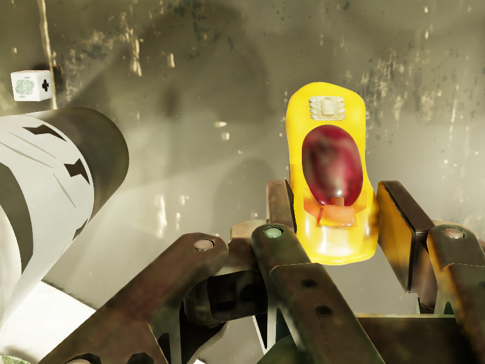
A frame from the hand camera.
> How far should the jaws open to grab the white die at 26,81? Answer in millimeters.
21 mm
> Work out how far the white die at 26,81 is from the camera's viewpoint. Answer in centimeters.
26.9 cm
